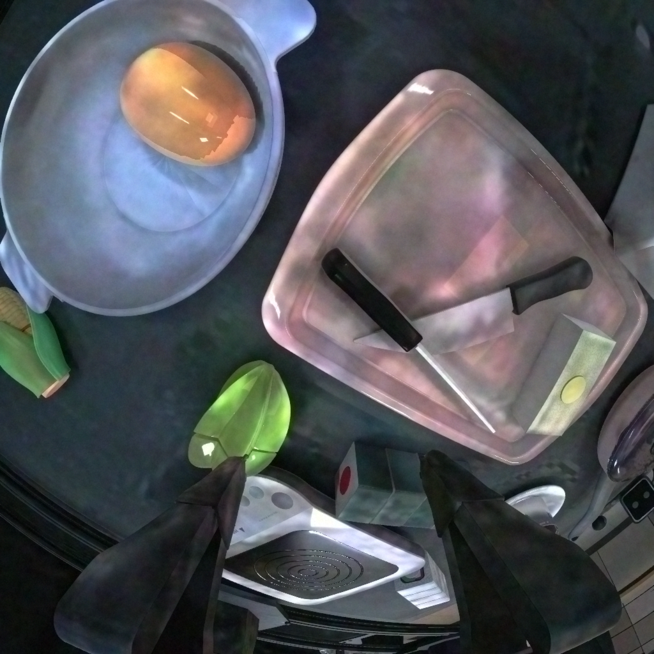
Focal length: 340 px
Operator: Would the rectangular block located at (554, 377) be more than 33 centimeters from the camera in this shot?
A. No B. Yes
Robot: A
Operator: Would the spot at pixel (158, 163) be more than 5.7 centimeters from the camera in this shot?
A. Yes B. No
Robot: A
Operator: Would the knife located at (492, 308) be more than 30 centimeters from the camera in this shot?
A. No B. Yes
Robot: A
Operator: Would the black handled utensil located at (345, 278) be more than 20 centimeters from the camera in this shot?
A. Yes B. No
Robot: B
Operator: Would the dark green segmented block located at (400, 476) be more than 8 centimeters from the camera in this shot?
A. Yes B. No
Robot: A
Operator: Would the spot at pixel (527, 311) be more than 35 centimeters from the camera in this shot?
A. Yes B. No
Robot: B
